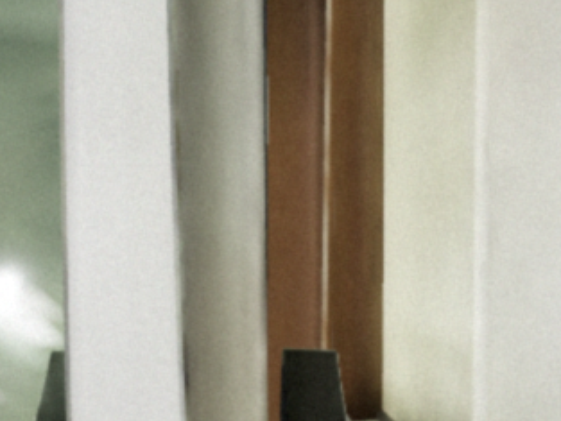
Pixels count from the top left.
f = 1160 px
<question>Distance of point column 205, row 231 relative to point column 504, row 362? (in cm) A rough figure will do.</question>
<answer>14</answer>
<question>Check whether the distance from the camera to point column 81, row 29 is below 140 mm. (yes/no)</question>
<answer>Yes</answer>
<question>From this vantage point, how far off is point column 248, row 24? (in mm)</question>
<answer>131</answer>
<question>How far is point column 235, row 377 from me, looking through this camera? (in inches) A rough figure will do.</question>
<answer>5</answer>
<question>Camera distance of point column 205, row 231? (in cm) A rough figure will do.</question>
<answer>13</answer>
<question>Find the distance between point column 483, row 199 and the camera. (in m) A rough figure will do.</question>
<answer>0.26</answer>
